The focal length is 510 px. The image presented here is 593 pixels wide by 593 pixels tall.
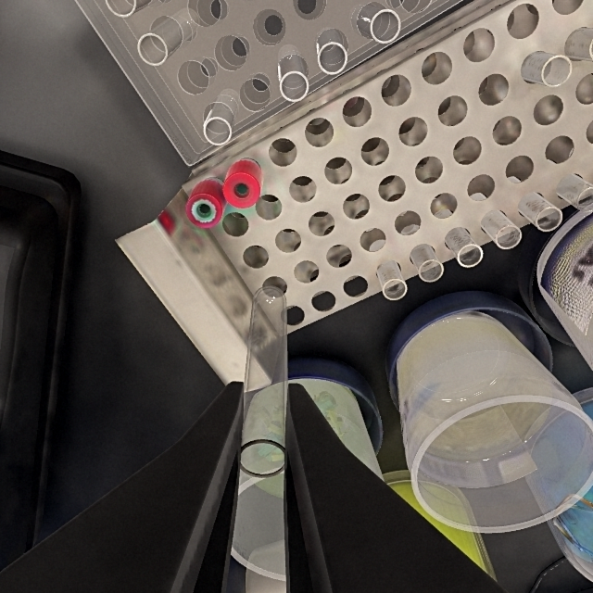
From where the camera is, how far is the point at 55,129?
0.938 feet

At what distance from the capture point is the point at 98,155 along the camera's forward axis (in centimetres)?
29.3

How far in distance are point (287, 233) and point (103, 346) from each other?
0.165 meters

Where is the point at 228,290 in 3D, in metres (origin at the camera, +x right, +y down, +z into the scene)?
(-0.032, -0.003, 0.245)

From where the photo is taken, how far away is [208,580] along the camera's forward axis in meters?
0.090

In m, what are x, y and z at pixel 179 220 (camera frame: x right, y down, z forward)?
(-0.052, -0.034, 0.227)

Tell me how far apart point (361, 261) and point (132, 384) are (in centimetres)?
20.6

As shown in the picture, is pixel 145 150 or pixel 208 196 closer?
pixel 208 196

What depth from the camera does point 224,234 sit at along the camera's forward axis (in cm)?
25.1

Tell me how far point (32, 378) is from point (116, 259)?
88mm

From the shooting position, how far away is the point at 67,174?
285 millimetres

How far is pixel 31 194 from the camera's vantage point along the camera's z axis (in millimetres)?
276

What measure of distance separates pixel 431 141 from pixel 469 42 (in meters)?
0.069

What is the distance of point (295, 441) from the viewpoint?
3.39 inches

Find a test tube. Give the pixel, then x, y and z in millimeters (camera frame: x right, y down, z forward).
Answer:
(568,187), at (123, -49, 232)

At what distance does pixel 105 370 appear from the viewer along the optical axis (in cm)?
36.6

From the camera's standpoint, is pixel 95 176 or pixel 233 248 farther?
pixel 95 176

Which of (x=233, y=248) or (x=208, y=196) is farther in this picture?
(x=233, y=248)
